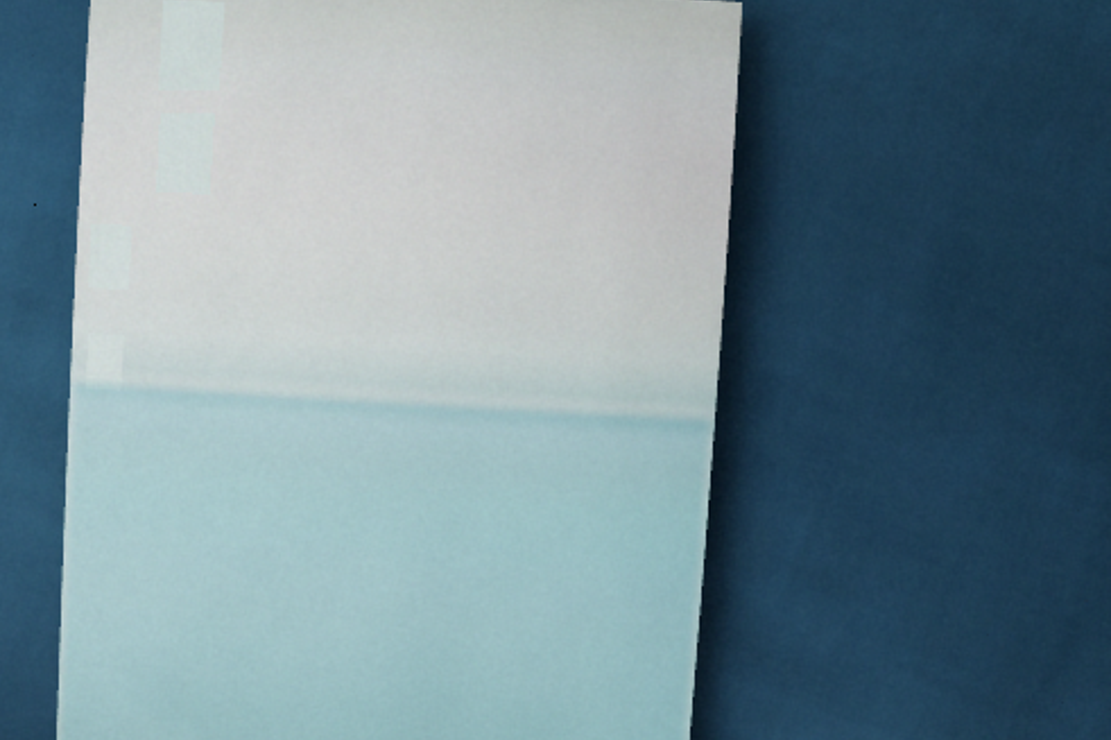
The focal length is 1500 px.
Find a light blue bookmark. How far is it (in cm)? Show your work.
Position in the image: (523, 256)
Edge pixels: (63, 586), (698, 618)
Span in the image = √((698 - 63)² + (618 - 586)²) = 636 px
Actual span ≈ 6.8 cm
Distance = focal length × actual span / span in the image = 1500 × 6.8 / 636 = 16.0 cm
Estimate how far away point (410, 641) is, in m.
0.16
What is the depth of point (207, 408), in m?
0.16
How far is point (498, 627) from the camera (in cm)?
15.7
